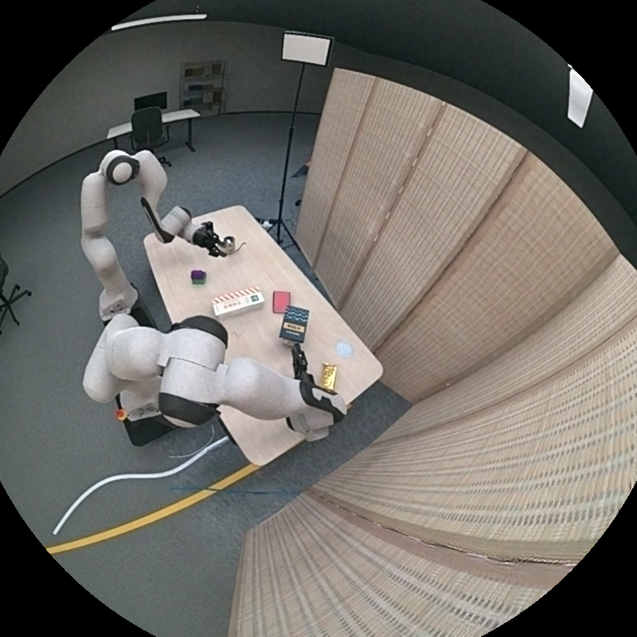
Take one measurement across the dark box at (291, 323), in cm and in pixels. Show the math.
Actual size ≈ 9.6 cm
Endpoints: (282, 321), (306, 327)
Size in pixels = √((306 − 282)² + (327 − 321)²) = 25 px
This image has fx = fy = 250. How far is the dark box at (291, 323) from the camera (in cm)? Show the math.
Depth = focal length × actual size / size in pixels = 250 × 9.6 / 25 = 96.0 cm
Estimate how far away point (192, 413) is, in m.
0.349
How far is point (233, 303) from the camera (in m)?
1.022
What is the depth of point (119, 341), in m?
0.359
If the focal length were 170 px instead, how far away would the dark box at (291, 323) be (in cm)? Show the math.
Depth = focal length × actual size / size in pixels = 170 × 9.6 / 25 = 65.3 cm
